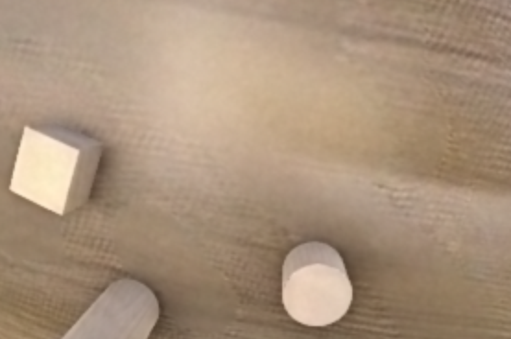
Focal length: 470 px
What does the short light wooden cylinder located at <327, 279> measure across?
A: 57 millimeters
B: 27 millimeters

B

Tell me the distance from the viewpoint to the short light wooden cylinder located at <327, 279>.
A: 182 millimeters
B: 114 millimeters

A

